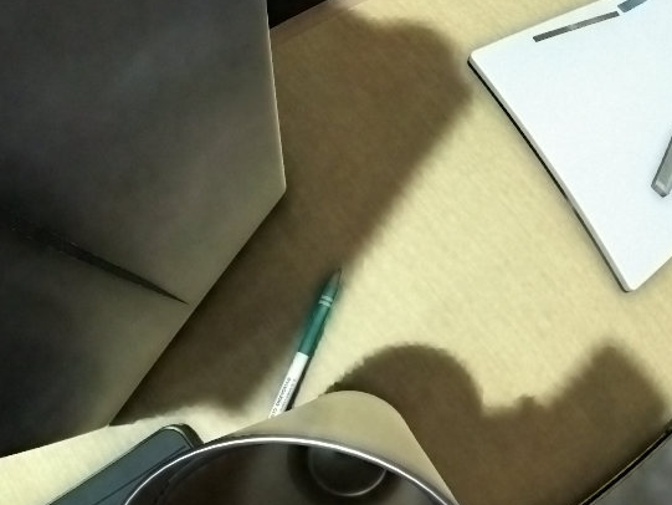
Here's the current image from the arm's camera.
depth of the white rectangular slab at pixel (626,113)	30.7 centimetres.
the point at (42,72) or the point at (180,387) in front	The point at (42,72).
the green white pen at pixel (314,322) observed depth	26.9 centimetres.
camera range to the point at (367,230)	29.3 centimetres.
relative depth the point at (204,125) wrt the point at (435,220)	-14.6 centimetres.
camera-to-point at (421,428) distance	26.5 centimetres.
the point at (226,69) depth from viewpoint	13.9 centimetres.
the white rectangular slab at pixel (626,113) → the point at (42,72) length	36.8 centimetres.
